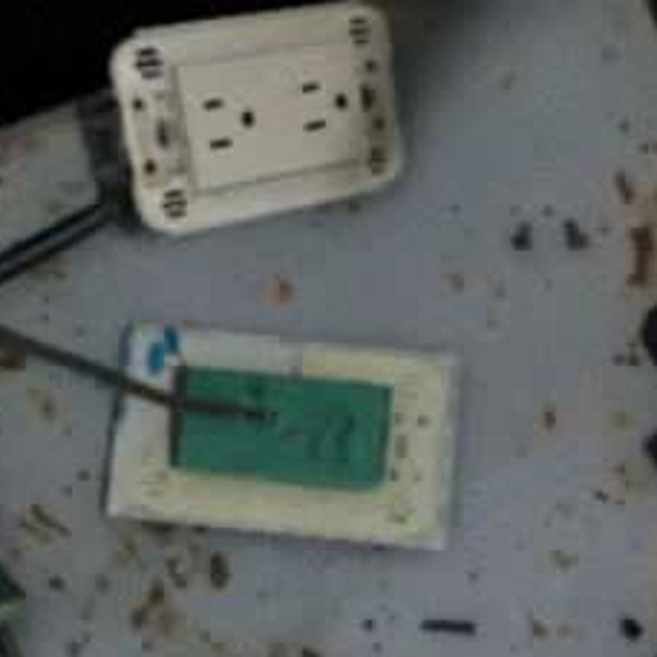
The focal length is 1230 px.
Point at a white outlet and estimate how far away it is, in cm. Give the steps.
Pixel: (223, 119)
Opposite edges: (244, 17), (276, 212)
Span in the image = √((276 − 244)² + (212 − 17)²) = 198 px
Real span ≈ 6.4 cm
Distance = focal length × real span / span in the image = 1230 × 6.4 / 198 = 39.8 cm
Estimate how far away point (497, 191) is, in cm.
45.7
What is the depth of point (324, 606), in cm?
43.8
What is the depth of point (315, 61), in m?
0.422
